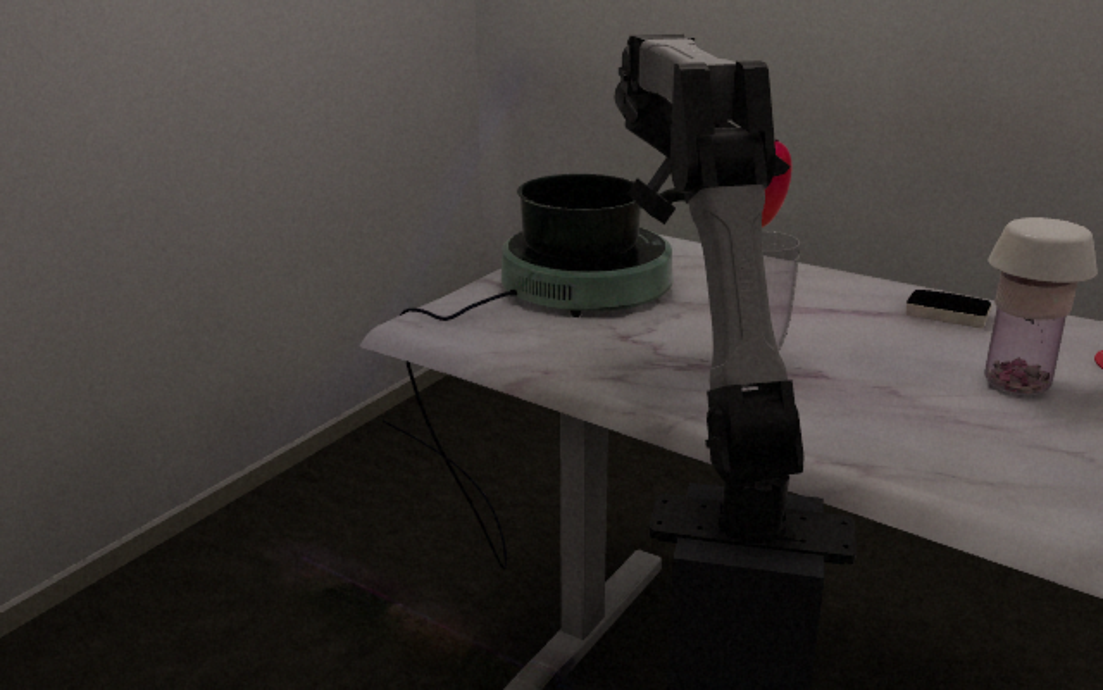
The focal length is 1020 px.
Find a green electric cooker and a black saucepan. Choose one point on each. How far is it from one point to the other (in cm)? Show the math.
Green electric cooker: at (652, 257), depth ≈ 156.6 cm
Black saucepan: at (560, 204), depth ≈ 169.3 cm
Gap in the image plane ≈ 17.1 cm
Depth gap = 169.3 - 156.6 = 12.7 cm
Total distance = √(gap in the image plane² + depth gap²) = √(17.1² + 12.7²) = 21.3 cm
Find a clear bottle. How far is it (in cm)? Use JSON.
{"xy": [1026, 361], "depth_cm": 125.2}
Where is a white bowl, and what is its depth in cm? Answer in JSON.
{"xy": [1033, 240], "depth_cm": 119.4}
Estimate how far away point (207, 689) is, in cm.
181.2
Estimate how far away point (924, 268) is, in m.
2.328
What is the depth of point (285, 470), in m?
2.502
